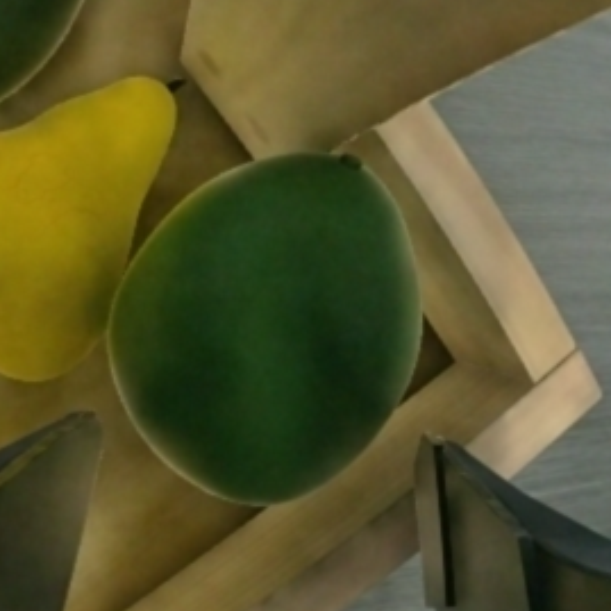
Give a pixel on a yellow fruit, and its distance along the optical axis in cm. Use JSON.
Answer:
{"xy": [32, 264], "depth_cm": 12.8}

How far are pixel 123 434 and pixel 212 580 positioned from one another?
1.95 inches

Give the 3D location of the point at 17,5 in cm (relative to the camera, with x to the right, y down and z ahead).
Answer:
(-6.4, -7.1, 13.3)

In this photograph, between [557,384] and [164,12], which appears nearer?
[557,384]

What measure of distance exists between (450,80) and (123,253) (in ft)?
0.312

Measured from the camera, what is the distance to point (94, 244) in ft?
0.452

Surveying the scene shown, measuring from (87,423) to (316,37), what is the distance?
0.092m

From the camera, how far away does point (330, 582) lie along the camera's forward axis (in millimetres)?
150

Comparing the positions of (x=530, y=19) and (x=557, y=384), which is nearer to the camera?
(x=530, y=19)

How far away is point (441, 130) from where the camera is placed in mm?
152

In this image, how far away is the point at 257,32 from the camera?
120mm

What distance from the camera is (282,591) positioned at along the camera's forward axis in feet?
0.483

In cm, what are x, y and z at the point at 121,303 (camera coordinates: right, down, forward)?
(-3.9, -0.1, 13.7)

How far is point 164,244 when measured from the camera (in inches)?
5.12

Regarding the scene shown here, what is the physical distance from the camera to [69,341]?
141 mm

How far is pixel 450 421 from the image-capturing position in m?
0.172

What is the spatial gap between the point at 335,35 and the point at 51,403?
13.5 cm
